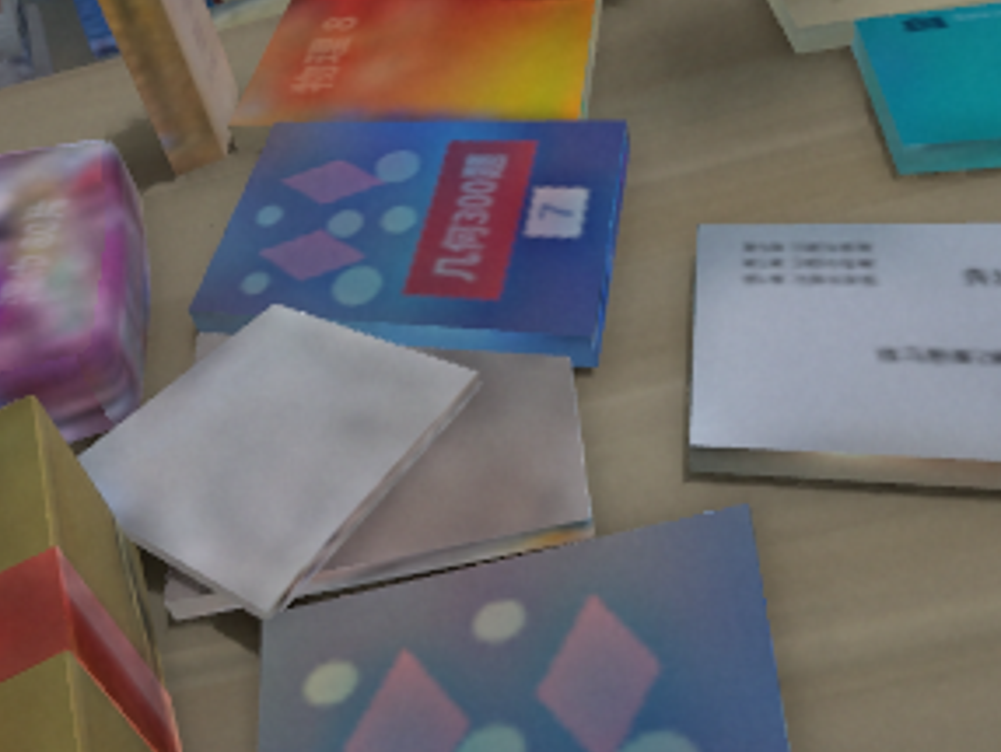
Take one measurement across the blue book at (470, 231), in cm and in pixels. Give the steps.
True size ≈ 22.6 cm
Edges: (234, 210), (615, 244)
Apparent size = √((615 − 234)² + (244 − 210)²) = 383 px
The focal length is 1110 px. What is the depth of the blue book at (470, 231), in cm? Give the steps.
Distance = focal length × true size / apparent size = 1110 × 22.6 / 383 = 65.5 cm
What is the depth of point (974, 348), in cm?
47.8
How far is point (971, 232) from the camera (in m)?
0.53
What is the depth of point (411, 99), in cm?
71.1
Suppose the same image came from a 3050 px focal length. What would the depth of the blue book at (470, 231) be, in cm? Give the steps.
Distance = focal length × true size / apparent size = 3050 × 22.6 / 383 = 180.0 cm
